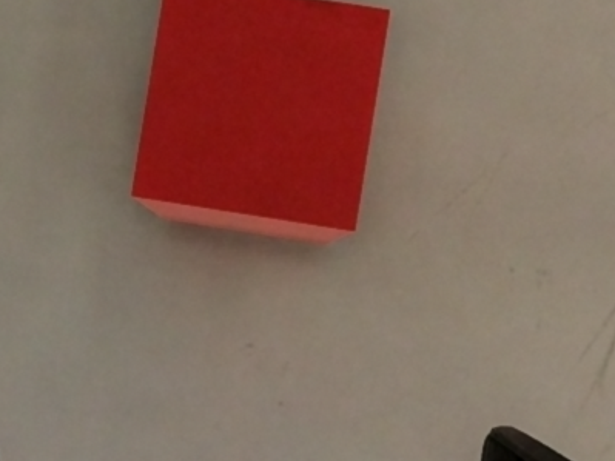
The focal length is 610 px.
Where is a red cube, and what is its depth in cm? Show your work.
Pixel: (262, 165)
Edge pixels: (148, 93), (371, 129)
Size in the image = sqrt((371 - 148)**2 + (129 - 93)**2) = 226 px
Real size ~ 5.0 cm
Depth = focal length * real size / size in the image = 610 * 5.0 / 226 = 13.5 cm
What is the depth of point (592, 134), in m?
0.184
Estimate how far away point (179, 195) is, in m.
0.135
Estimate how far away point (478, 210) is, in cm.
18.4
